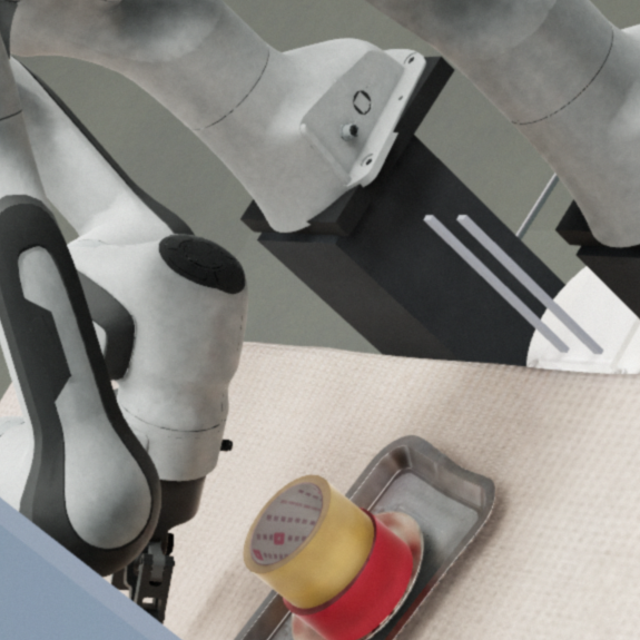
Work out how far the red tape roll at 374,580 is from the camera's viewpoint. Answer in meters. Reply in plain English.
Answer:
1.94 m.
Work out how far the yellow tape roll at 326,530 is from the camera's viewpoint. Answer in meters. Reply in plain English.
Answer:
1.91 m.
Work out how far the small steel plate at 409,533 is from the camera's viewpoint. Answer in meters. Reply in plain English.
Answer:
1.99 m.
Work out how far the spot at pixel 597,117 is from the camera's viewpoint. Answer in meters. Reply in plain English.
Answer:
1.95 m.
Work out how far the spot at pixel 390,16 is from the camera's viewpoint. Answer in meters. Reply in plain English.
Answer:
1.94 m.
